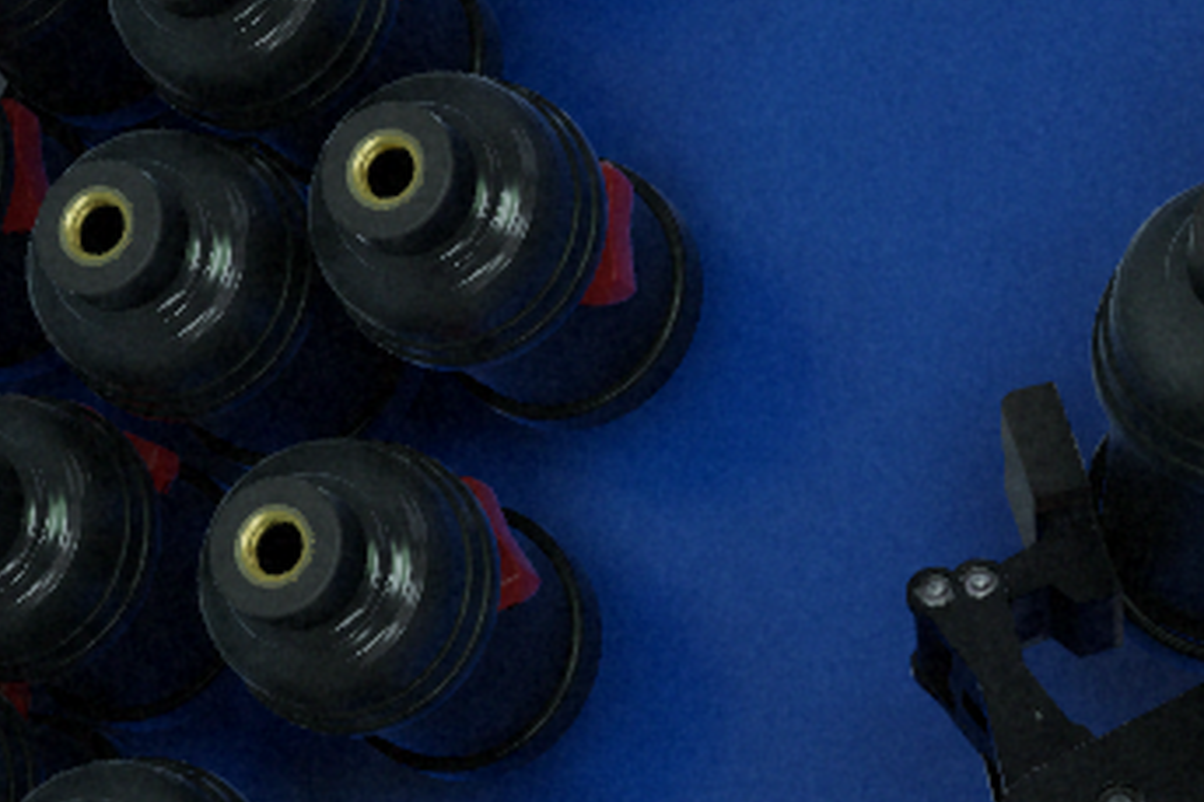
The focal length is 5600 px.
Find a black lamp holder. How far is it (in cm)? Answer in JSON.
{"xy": [89, 548], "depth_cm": 77.4}
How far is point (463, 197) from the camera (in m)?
0.755
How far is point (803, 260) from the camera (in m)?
0.810
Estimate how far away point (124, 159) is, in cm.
78.0
